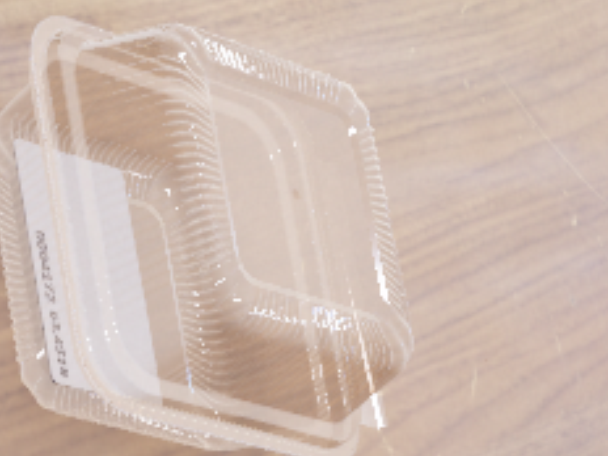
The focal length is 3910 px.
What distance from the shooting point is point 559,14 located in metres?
1.616

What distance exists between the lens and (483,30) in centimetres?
156.3

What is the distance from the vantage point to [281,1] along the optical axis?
4.769 ft

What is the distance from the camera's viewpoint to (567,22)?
161.9 centimetres

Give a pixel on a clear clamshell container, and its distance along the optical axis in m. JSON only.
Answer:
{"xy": [134, 229], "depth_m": 1.216}

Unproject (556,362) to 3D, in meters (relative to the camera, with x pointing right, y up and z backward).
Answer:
(0.097, -0.052, -1.510)

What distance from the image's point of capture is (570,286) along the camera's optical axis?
153.9cm

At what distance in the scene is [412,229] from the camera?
1.465m

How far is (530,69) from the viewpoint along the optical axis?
1580mm

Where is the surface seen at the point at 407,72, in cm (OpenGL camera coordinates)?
(4.0, 6.0, -150.5)

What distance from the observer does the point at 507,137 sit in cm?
154.5
